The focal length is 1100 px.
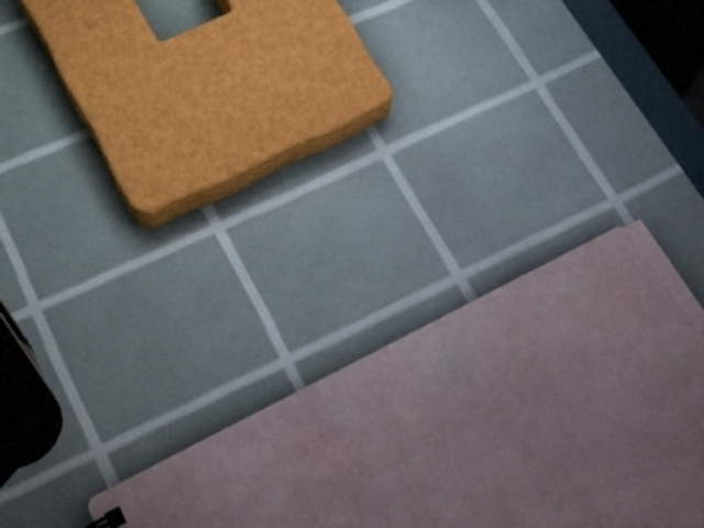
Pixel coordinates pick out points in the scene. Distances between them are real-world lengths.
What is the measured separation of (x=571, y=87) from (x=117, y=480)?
155 millimetres

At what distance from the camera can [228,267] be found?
0.272 m

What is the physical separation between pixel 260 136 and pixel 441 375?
75 millimetres

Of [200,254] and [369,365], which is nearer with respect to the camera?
[369,365]

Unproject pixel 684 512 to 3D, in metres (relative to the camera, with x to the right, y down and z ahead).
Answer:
(0.074, 0.055, 0.243)

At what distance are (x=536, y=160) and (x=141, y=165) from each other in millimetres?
102

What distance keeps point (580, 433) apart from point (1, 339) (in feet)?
0.498

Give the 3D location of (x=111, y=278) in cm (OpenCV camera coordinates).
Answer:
(-5.9, 0.4, 27.0)

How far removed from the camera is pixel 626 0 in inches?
24.01

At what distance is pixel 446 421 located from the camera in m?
0.249

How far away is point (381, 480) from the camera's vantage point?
0.243m

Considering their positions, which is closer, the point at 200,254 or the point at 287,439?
the point at 287,439

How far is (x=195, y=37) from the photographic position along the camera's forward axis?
0.928 ft

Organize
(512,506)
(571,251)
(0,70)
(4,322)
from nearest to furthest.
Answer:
(4,322) → (512,506) → (571,251) → (0,70)

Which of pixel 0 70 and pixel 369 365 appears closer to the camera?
pixel 369 365

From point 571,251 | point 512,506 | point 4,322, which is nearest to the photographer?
point 4,322

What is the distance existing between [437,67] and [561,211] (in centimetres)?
5.2

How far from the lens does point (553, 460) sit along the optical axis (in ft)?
0.809

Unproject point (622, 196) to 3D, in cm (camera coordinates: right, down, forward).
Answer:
(7.0, -1.8, 28.4)

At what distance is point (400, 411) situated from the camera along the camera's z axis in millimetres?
249

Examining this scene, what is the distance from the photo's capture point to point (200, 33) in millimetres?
284

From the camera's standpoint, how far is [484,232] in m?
0.278

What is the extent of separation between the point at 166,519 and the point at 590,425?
0.097 metres
